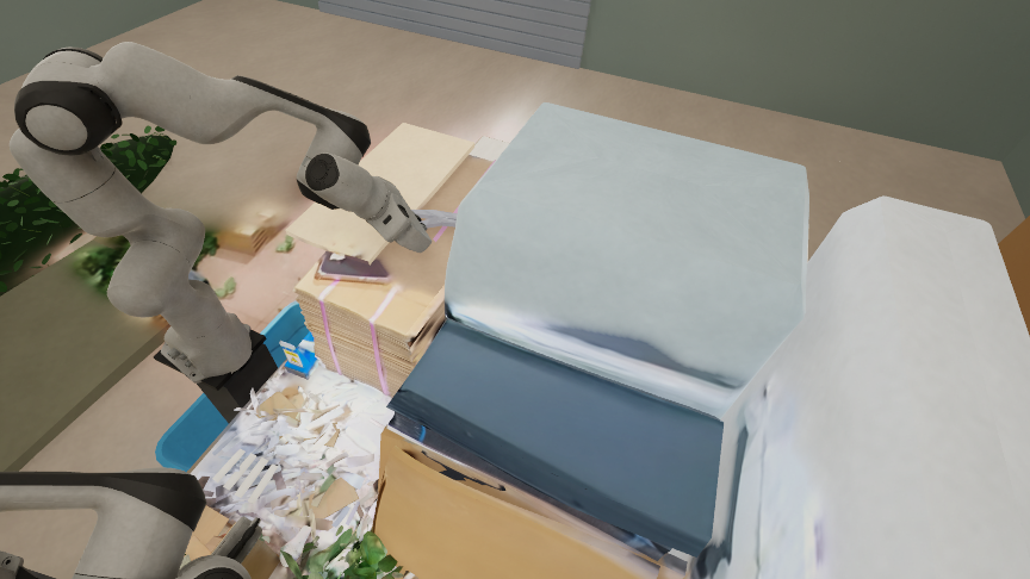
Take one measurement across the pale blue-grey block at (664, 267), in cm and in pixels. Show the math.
Physical size ~ 52.7 cm
Edges: (456, 217), (805, 302)
Size in pixels = sqrt((805 - 456)**2 + (302 - 217)**2) = 359 px
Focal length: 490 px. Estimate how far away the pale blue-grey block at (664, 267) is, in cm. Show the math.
Depth = focal length * physical size / size in pixels = 490 * 52.7 / 359 = 71.9 cm
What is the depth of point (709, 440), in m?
0.79
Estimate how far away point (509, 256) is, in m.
0.82
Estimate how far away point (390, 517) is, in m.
0.90
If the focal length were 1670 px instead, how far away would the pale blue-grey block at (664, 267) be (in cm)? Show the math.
Depth = focal length * physical size / size in pixels = 1670 * 52.7 / 359 = 245.2 cm
